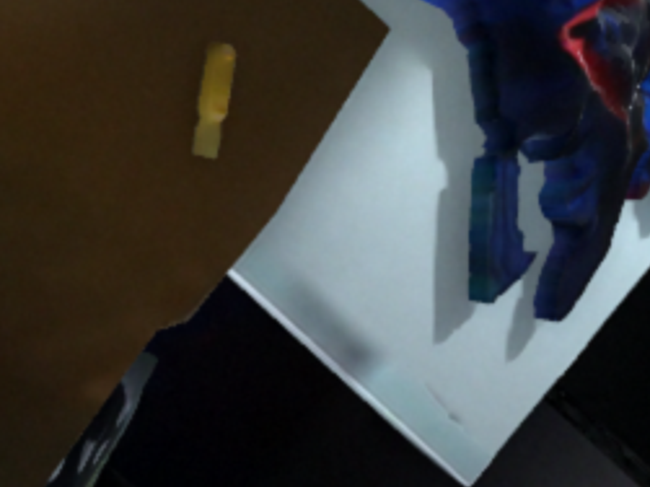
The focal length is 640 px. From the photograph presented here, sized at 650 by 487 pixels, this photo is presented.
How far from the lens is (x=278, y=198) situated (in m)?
0.343

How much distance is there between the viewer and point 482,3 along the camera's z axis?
1.144 feet

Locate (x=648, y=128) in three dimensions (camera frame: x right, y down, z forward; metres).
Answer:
(0.164, -0.064, 0.377)

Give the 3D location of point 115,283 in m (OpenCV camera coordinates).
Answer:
(-0.111, 0.021, 0.322)

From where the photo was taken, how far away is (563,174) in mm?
374

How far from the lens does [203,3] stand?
32.5 centimetres

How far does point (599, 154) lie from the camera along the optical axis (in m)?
0.367

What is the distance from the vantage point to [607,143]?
0.365 meters

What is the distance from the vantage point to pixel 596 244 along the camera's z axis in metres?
0.380

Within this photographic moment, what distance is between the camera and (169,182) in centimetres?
32.7

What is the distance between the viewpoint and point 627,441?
860 mm
